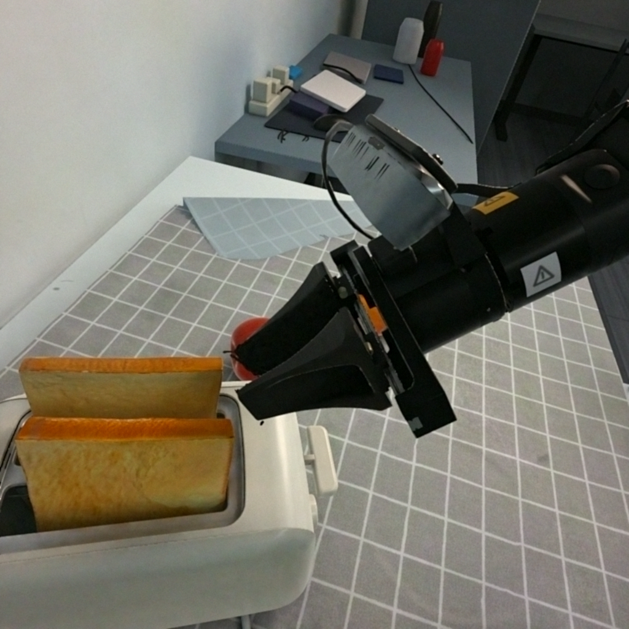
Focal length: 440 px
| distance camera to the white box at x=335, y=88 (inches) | 50 |
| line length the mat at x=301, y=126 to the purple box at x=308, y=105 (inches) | 3 |
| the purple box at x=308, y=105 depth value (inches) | 46 |
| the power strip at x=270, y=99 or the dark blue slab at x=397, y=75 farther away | dark blue slab |
